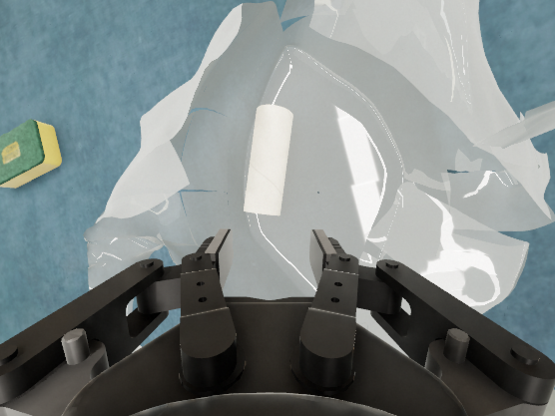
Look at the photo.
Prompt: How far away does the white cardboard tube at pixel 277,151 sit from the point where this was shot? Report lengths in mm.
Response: 257

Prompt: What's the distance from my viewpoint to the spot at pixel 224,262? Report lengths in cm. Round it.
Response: 13

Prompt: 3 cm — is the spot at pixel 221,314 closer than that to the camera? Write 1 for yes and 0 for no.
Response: 0

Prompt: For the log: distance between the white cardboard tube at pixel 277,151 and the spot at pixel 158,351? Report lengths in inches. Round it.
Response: 9

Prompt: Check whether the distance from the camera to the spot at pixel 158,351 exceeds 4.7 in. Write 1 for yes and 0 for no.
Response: 0

